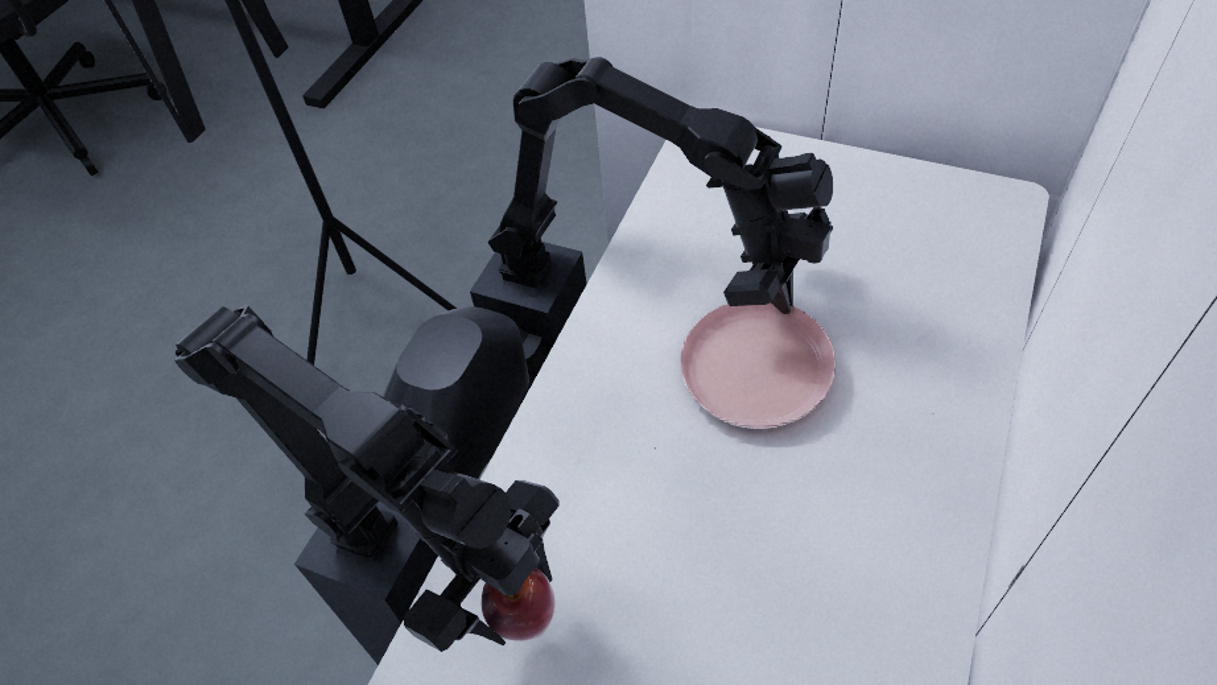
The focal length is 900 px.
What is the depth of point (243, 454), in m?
2.065
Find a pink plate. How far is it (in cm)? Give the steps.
Position in the image: (738, 357)
Endpoints: (679, 365), (835, 365)
Size in the image = 835 − 679 = 156 px
Real size ≈ 20.1 cm
Depth = focal length × real size ÷ size in the image = 900 × 20.1 ÷ 156 = 116.0 cm
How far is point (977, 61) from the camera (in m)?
1.330
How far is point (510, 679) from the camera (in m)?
0.975
